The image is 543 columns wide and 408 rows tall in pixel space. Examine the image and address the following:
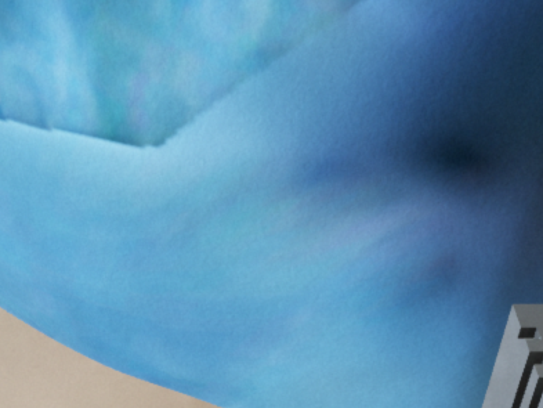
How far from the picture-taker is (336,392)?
0.264m

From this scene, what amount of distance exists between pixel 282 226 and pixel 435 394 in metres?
0.061

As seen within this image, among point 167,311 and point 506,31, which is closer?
point 506,31

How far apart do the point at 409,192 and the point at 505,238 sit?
2.3 cm

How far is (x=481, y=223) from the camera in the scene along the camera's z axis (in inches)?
8.81

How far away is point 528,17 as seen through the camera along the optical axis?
19.8 centimetres

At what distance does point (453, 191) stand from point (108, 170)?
7.6 cm

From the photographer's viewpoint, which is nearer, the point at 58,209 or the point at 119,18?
the point at 119,18

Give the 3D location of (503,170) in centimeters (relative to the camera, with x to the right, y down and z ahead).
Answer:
(4.7, -0.7, 21.5)

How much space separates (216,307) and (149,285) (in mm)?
17

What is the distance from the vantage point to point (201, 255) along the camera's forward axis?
241 mm

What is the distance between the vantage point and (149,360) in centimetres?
28.1

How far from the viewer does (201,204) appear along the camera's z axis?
23.0 cm

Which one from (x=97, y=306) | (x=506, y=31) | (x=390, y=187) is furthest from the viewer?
(x=97, y=306)

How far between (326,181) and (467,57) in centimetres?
3.9

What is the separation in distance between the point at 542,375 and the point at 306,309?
0.403ft

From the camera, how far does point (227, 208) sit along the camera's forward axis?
229 mm

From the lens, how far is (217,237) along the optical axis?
0.236 metres

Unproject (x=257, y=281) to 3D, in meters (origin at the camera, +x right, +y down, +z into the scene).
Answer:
(-0.003, 0.018, 0.243)

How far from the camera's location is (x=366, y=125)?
0.213 m

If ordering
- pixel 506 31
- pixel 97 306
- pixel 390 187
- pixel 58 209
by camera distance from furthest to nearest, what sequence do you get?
1. pixel 97 306
2. pixel 58 209
3. pixel 390 187
4. pixel 506 31

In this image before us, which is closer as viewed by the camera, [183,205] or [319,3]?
[319,3]

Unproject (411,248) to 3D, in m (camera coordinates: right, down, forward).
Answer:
(0.030, 0.010, 0.230)
